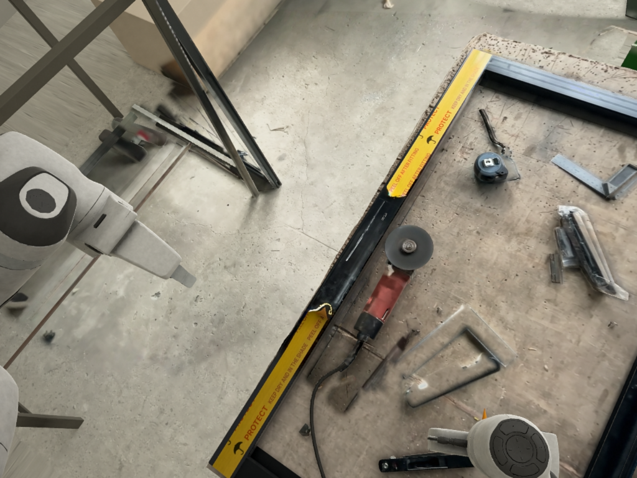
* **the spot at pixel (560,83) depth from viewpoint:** 1152 mm
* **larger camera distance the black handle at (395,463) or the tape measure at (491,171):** the tape measure
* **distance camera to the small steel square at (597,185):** 1063 mm
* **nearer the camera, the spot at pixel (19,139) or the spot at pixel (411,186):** the spot at pixel (19,139)
